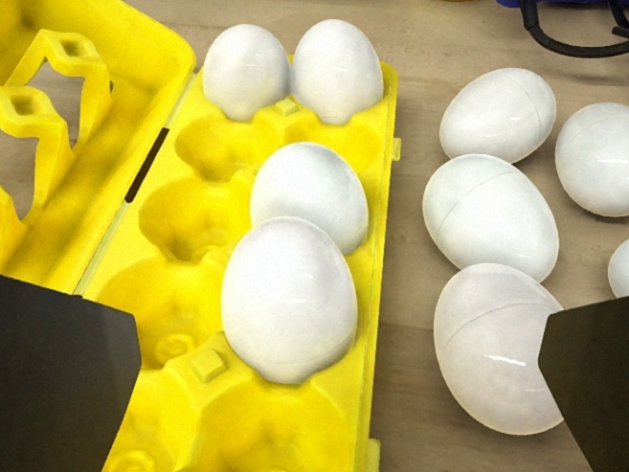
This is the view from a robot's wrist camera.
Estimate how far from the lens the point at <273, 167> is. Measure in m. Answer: Around 0.212 metres.
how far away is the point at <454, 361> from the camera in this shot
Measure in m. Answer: The point at <454, 361> sits about 0.195 metres away.
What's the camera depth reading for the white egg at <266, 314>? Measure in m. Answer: Around 0.182 metres.
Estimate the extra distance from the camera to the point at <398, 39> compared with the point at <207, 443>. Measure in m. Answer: The point at <398, 39> is farther by 0.221 metres.
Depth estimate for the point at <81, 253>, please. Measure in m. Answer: It's roughly 0.230 metres from the lens.
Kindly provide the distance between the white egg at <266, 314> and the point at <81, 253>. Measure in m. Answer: 0.089 metres or so.
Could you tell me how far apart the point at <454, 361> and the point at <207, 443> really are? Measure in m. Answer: Around 0.080 metres, point to point.
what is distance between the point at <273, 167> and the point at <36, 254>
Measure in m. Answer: Roughly 0.113 metres in a straight line.
